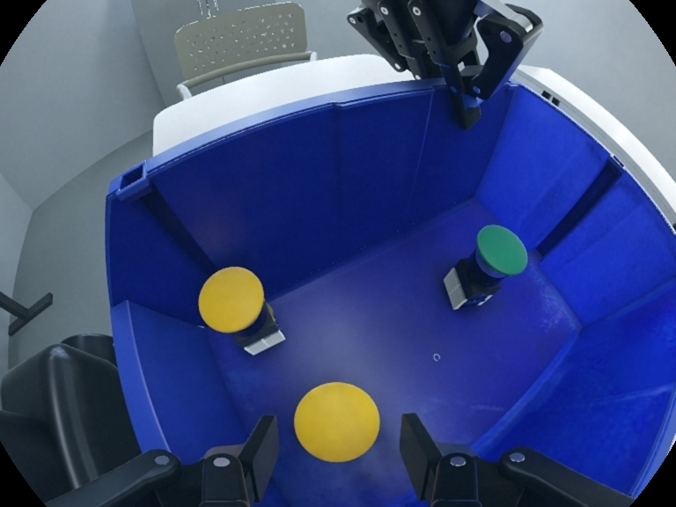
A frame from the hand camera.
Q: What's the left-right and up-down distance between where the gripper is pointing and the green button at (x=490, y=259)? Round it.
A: Roughly 10 cm right and 8 cm up.
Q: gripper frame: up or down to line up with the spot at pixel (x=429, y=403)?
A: Move the gripper down.
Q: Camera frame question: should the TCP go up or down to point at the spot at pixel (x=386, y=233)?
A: It's up.
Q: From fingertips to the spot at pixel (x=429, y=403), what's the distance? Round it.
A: The spot at pixel (x=429, y=403) is 10 cm away.
